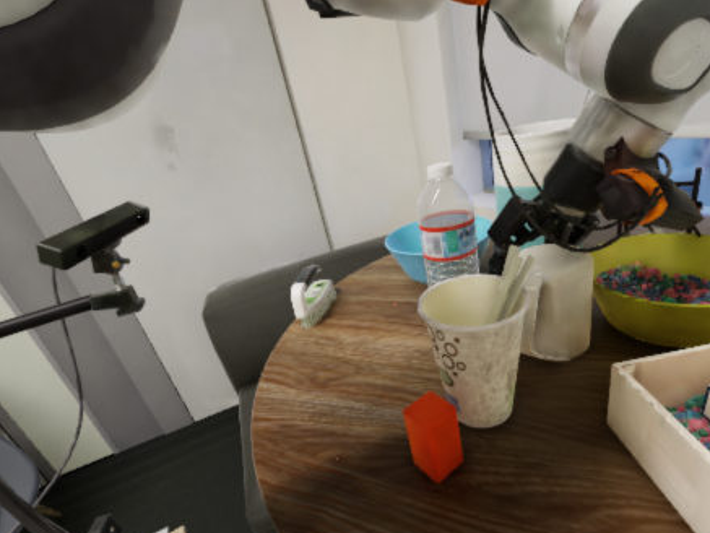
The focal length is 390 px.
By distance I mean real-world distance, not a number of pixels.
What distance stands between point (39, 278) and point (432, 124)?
178.1 cm

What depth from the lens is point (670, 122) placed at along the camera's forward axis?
0.352 meters

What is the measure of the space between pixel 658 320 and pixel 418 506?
10.74 inches

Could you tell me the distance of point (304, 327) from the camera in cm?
56.5

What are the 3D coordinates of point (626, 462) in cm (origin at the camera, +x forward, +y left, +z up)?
(25.9, -20.1, -14.5)

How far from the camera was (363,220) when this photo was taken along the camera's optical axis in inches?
81.17

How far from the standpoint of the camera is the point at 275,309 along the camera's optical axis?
1.622 meters

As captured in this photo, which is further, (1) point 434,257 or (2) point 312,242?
(2) point 312,242

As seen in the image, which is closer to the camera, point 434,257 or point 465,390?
point 465,390

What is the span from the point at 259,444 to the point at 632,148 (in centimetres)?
46.3

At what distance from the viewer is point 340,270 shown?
1.701 metres

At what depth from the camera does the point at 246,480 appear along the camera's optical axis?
1185 millimetres

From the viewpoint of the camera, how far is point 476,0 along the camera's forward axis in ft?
1.042

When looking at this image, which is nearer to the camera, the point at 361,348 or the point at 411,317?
the point at 361,348

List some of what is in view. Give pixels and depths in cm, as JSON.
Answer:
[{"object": "patterned cup", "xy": [475, 377], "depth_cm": 29.3}, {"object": "yellow bowl", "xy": [697, 257], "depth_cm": 41.3}, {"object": "light wooden box", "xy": [662, 444], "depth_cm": 22.5}, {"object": "clear water bottle", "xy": [441, 239], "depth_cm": 41.7}]

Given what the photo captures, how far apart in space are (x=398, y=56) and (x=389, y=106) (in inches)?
8.66

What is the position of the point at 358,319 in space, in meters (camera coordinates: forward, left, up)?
(0.554, -0.007, -0.078)

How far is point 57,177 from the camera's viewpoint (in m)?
1.619
